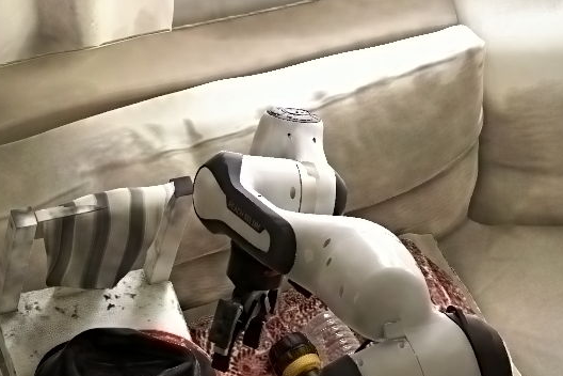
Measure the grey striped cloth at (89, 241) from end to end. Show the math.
Physical size ≈ 15.7 cm
Opposite edges: (44, 247), (157, 233)
Size in the image = √((157 − 44)² + (247 − 233)²) = 114 px
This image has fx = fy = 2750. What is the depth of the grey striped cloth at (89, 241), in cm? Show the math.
Distance from the camera = focal length × physical size / size in the image = 2750 × 15.7 / 114 = 378.7 cm
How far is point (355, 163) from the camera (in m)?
4.092
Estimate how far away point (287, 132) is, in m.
3.322
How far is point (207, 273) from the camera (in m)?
4.213
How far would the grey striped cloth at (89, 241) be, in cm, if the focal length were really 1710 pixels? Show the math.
Distance from the camera = focal length × physical size / size in the image = 1710 × 15.7 / 114 = 235.5 cm
